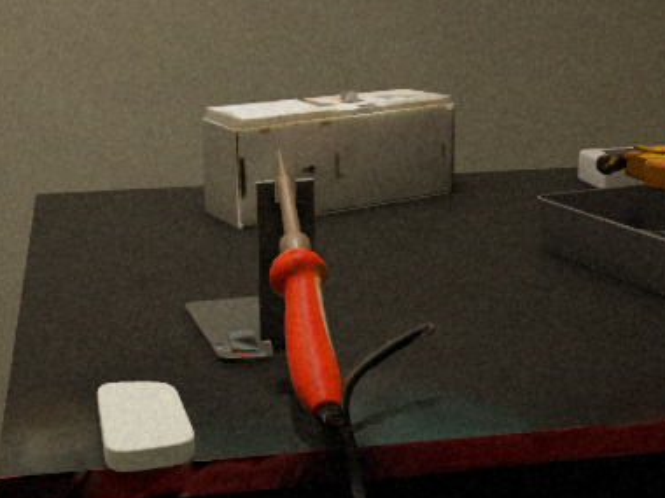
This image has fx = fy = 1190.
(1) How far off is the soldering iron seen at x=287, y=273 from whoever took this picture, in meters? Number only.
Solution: 0.592
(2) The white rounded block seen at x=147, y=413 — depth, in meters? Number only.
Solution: 0.548
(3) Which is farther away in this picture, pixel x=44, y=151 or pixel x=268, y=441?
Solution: pixel x=44, y=151
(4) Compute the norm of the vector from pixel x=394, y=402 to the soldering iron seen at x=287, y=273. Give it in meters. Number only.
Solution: 0.084
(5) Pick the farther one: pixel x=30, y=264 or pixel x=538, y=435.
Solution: pixel x=30, y=264
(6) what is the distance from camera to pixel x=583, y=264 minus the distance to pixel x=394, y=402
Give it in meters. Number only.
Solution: 0.239
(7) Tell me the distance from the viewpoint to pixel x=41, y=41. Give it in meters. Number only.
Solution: 1.997
